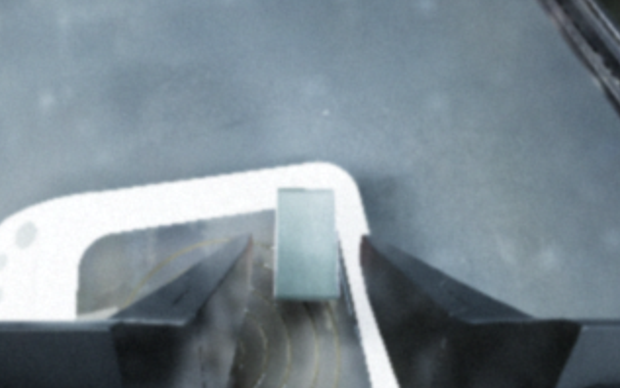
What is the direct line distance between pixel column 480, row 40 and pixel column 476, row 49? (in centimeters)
1.0 cm
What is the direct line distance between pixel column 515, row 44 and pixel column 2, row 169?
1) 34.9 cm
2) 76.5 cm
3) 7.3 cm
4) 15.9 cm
1) 34.9 cm
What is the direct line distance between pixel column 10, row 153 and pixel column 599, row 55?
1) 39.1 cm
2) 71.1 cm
1) 39.1 cm
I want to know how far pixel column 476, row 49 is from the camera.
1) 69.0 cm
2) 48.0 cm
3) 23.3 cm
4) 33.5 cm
3) 23.3 cm
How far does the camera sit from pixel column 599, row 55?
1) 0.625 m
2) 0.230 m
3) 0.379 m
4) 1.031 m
2) 0.230 m
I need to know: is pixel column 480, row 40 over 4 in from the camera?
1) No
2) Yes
2) Yes
